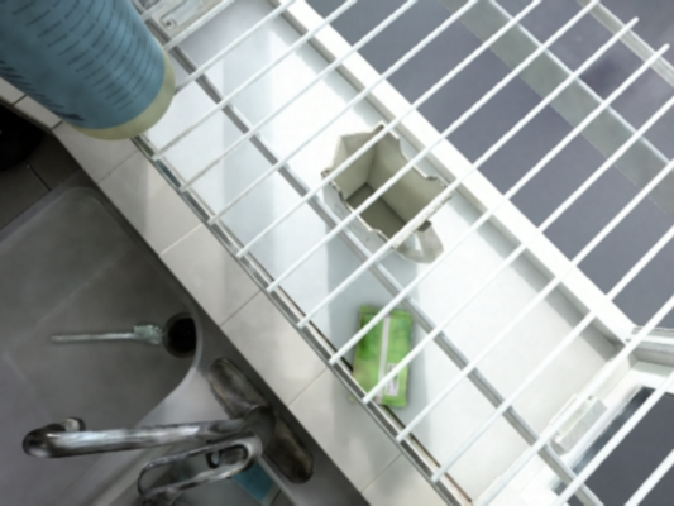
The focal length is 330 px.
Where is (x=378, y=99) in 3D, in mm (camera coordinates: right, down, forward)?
(66, -242, 525)

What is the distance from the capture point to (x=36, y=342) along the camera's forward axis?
81.0 cm

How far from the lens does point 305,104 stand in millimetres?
550

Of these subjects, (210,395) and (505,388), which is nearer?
(505,388)

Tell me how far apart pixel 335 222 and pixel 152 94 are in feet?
0.383

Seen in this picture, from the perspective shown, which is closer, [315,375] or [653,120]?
[653,120]

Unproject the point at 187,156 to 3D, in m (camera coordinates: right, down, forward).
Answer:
(-0.240, -0.156, 0.534)

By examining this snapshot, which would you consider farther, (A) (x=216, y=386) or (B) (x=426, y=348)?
(A) (x=216, y=386)

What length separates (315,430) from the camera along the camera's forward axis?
48.2cm

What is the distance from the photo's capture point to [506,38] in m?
0.218

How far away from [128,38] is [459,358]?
0.728 ft

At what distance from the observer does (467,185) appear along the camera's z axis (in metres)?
0.508

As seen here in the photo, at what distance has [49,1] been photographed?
4.45 inches

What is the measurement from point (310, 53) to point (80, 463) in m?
1.011

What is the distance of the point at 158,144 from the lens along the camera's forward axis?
53.6cm

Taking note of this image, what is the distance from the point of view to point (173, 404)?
562 mm

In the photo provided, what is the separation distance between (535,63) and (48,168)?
0.782 metres

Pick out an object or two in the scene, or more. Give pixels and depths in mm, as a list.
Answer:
- brush [144, 333]: 810 mm
- silver faucet [294, 457]: 544 mm
